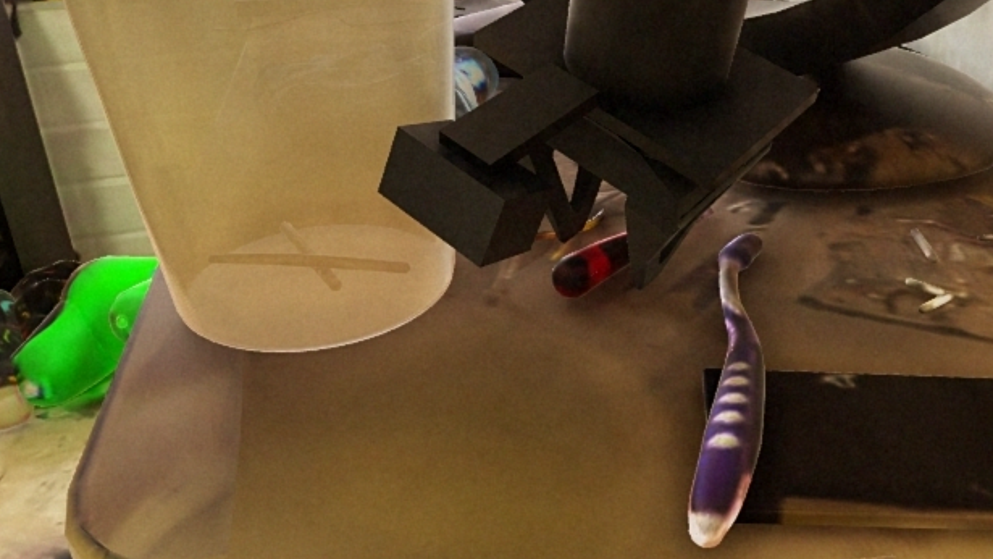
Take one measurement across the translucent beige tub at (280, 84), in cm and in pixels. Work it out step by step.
True size ≈ 12.2 cm
Opposite edges: (103, 112), (454, 112)
Apparent size = 454 - 103 = 351 px
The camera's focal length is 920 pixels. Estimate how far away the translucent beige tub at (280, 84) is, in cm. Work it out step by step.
Depth = focal length · true size / apparent size = 920 · 12.2 / 351 = 32.0 cm
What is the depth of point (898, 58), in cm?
58.5
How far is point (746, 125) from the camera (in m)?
0.30
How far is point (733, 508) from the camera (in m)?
0.25
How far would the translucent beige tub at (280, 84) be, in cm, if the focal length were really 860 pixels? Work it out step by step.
Depth = focal length · true size / apparent size = 860 · 12.2 / 351 = 29.9 cm
